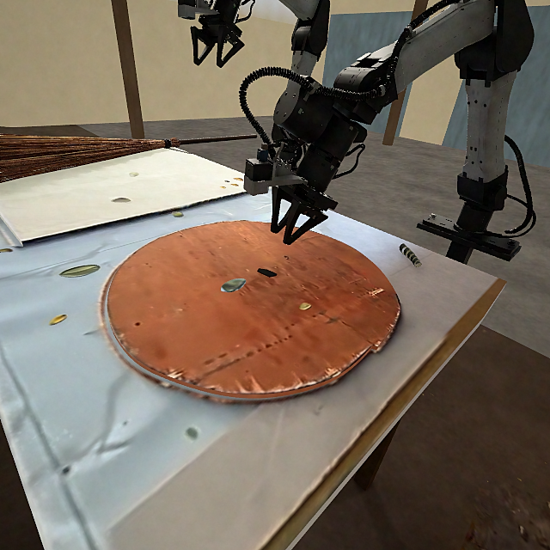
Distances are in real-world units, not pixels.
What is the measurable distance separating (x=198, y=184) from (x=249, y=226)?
12.23 inches

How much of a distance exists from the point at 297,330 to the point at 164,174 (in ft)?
2.525

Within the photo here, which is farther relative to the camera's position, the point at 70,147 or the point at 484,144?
the point at 70,147

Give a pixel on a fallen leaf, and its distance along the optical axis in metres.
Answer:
[82,271], 0.561 metres

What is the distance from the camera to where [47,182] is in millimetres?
886

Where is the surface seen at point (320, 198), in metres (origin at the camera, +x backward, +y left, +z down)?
(-0.496, -0.068, -0.114)

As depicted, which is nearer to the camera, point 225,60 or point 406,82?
point 406,82

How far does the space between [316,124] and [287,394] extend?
359mm

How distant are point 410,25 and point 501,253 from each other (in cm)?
48.5

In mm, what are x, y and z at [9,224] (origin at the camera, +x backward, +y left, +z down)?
(-666, 536, -102)

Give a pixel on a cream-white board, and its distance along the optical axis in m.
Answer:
(167, 171), 1.049 m

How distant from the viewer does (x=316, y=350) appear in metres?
0.436

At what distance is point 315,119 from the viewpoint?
455mm

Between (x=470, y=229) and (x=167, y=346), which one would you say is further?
(x=470, y=229)

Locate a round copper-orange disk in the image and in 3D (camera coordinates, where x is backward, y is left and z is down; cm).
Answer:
(239, 330), at (-45.7, 4.9, 7.7)

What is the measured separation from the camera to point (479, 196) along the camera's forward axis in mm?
683

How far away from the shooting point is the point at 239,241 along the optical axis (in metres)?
0.682

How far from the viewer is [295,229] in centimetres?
75.2

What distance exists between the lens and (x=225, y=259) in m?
0.616

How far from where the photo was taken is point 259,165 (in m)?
0.460
